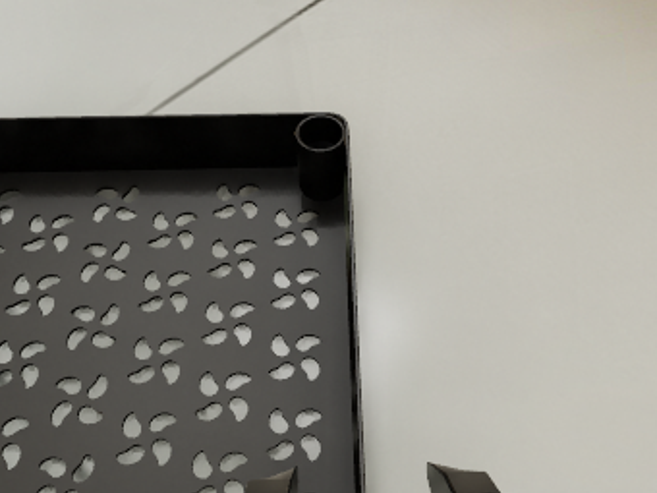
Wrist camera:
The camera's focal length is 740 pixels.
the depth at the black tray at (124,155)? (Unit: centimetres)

34.4 centimetres

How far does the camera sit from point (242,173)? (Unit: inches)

13.8 inches

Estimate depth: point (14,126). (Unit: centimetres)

32.8 centimetres

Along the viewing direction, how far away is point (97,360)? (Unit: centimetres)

29.8 centimetres

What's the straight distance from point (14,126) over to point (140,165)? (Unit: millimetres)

56 millimetres

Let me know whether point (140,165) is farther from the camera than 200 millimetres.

Yes

